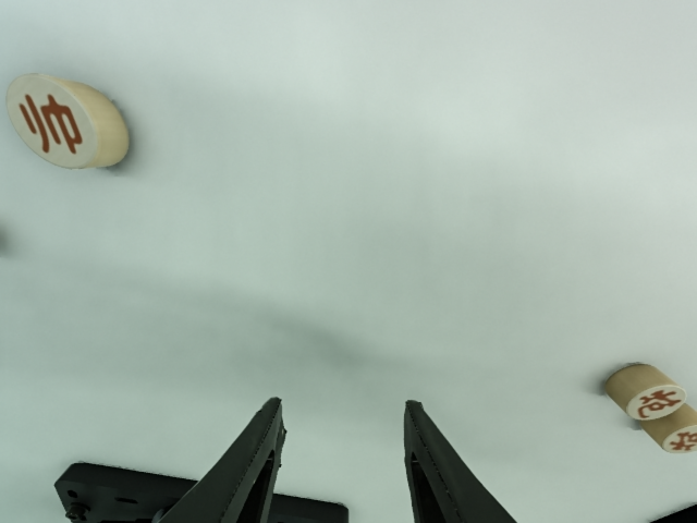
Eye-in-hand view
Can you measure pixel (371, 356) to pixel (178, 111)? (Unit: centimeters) 12.6cm
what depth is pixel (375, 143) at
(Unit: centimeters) 8.6cm
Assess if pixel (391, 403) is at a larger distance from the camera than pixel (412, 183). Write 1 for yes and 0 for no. 1
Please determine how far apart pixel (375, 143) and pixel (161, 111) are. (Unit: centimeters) 7.1cm
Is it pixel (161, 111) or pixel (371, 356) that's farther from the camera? pixel (371, 356)
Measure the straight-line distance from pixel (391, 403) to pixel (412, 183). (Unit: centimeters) 11.8cm
